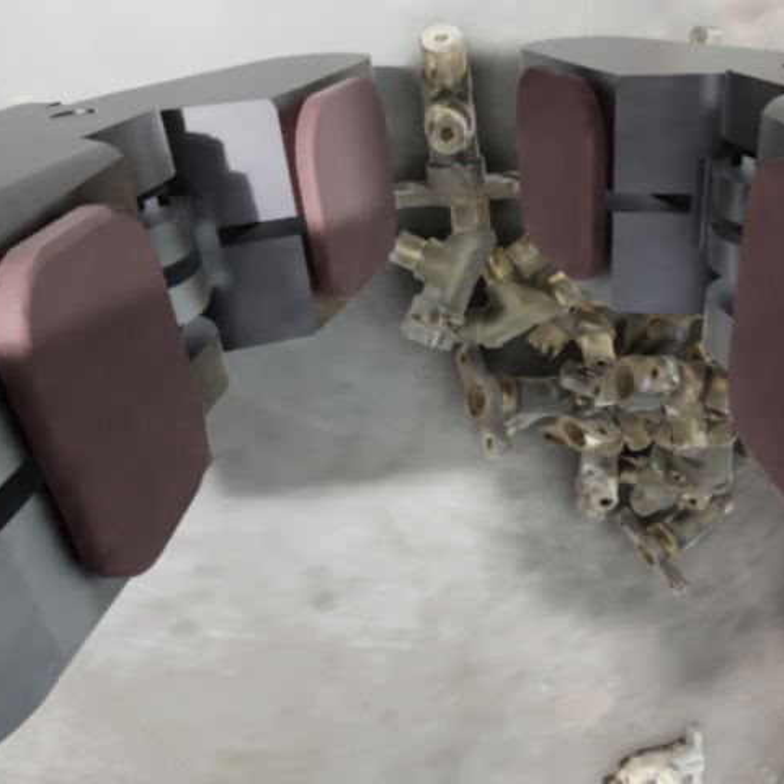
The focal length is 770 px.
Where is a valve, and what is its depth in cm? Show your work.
Position in the image: (631, 383)
Edge pixels: (591, 394), (705, 404)
Size in the image = sqrt((705 - 591)^2 + (404 - 394)^2) = 114 px
True size ≈ 3.3 cm
Depth = focal length * true size / size in the image = 770 * 3.3 / 114 = 22.3 cm
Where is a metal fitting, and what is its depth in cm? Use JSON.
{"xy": [453, 71], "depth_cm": 18.6}
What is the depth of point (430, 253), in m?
0.208
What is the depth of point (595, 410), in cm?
23.7
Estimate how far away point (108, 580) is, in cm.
6.6
